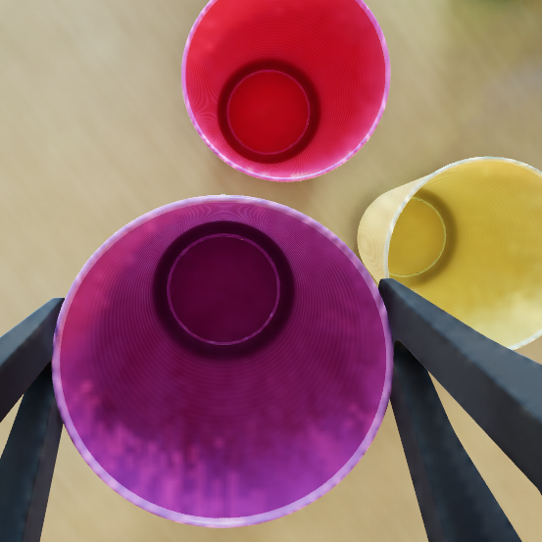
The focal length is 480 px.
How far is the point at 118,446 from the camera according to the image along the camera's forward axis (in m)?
0.119

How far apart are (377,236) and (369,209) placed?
48mm

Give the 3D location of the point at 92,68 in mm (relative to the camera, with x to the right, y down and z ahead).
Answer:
(-94, -107, 237)

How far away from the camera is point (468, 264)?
0.828 feet

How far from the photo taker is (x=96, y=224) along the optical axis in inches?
9.87

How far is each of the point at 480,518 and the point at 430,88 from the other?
0.218 metres

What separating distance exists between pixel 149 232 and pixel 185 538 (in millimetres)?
231

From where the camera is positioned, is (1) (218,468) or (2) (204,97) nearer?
(1) (218,468)

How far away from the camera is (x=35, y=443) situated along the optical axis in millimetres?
98

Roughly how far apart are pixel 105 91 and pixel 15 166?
63 millimetres

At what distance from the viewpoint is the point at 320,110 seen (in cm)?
24.7

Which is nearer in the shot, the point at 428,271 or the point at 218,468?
the point at 218,468

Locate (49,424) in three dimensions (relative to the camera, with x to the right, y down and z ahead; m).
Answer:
(-0.047, 0.033, 0.101)

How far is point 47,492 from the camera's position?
3.99 inches

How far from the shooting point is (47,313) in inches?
3.97

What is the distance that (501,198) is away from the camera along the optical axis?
0.713 ft

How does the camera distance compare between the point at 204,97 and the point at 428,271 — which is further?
the point at 428,271

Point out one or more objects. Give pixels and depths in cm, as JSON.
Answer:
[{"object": "reddish-pink plastic cup", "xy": [279, 50], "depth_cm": 23.0}, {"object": "purple plastic cup", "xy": [269, 350], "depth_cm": 18.5}]
